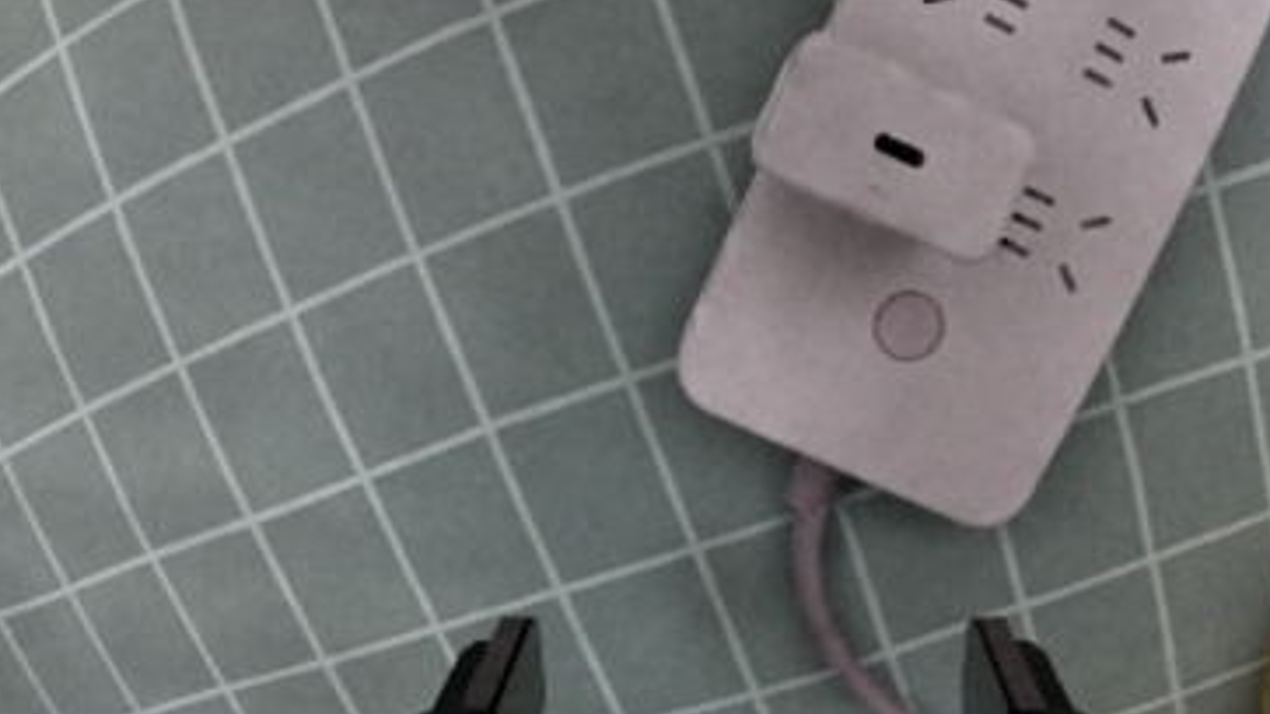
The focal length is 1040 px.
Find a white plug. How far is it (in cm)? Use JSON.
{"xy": [935, 166], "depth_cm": 17.1}
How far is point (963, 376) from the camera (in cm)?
23.0
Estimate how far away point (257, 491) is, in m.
0.27
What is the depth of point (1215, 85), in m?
0.21
